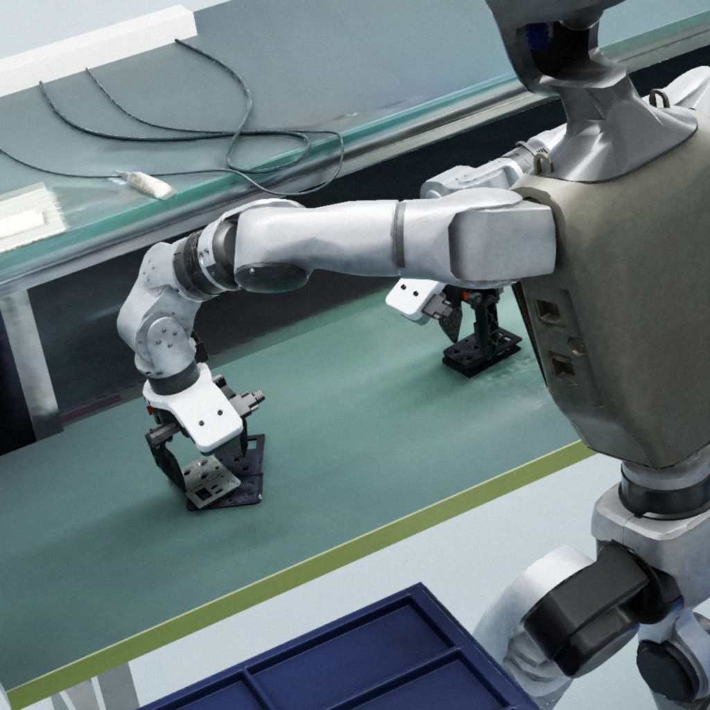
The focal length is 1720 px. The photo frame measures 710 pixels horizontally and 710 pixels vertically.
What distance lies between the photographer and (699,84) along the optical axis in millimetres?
1557

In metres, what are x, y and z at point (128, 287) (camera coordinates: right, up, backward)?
(-0.275, 0.082, -2.096)

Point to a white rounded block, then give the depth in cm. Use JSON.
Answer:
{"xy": [164, 192], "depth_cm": 178.3}

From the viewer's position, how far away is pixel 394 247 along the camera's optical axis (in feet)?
4.736

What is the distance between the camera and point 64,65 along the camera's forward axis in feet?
6.870

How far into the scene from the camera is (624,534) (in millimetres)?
1615

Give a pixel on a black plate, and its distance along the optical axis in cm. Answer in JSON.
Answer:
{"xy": [466, 344], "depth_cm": 185.9}

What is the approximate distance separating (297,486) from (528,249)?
402mm

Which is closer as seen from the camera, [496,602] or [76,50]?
[496,602]

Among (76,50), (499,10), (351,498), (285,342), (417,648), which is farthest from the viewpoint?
(76,50)

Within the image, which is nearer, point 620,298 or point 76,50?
point 620,298

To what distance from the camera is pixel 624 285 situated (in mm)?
1451

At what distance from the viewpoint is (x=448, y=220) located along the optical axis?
1.424 metres

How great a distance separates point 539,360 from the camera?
1.565m

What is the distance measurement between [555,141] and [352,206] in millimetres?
349

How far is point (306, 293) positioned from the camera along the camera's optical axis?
2.027 meters

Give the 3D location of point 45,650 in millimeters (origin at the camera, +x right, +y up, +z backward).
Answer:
(-277, -265, -1544)

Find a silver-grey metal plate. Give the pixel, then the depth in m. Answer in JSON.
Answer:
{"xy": [193, 486], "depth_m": 1.712}

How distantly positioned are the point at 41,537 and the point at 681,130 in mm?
726

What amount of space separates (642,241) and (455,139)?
90.4 centimetres
